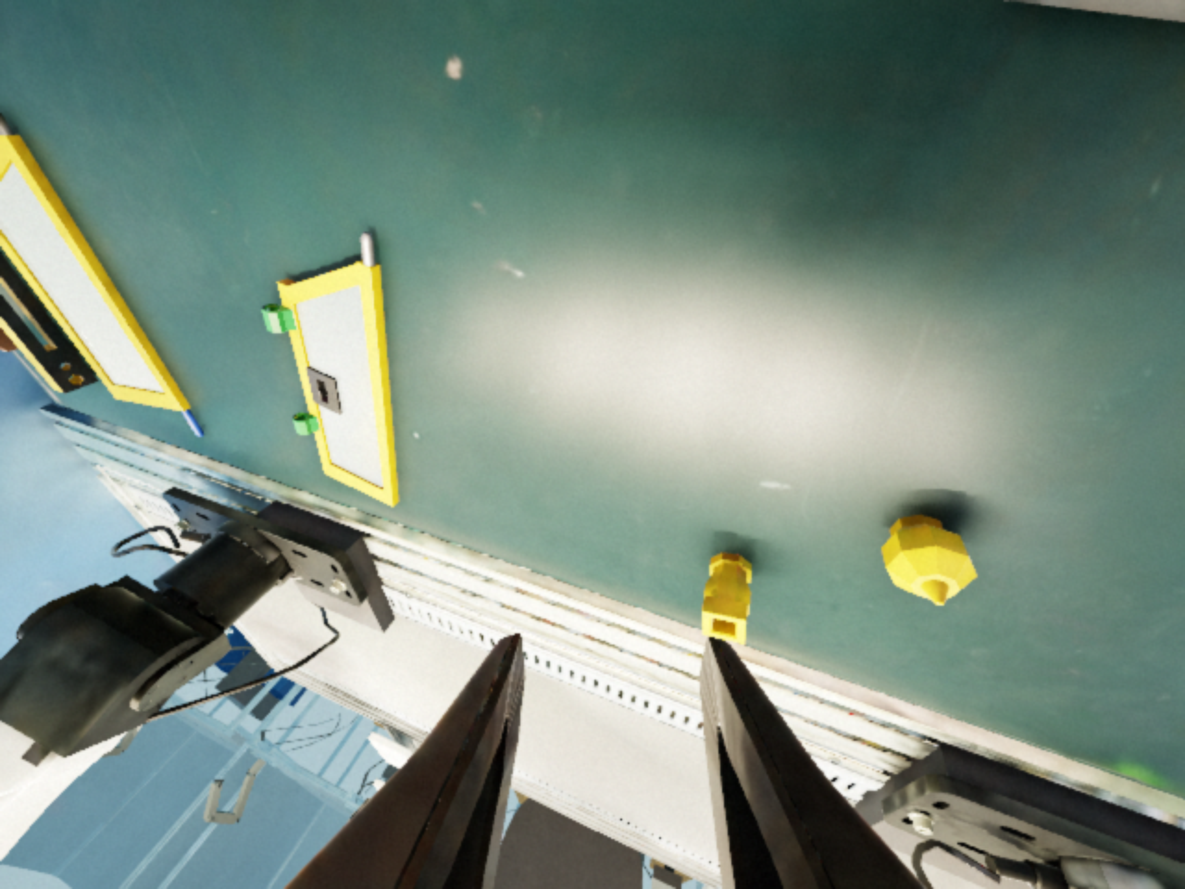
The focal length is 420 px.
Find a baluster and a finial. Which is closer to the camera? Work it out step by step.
Baluster: at (732, 604), depth ≈ 19.1 cm
Finial: at (913, 556), depth ≈ 15.2 cm
Compare the depths: 15.2 < 19.1
Answer: finial
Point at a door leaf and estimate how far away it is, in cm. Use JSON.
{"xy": [345, 391], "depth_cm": 23.9}
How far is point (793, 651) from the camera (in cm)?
24.3
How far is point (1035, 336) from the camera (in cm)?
12.3
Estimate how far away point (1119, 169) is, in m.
0.10
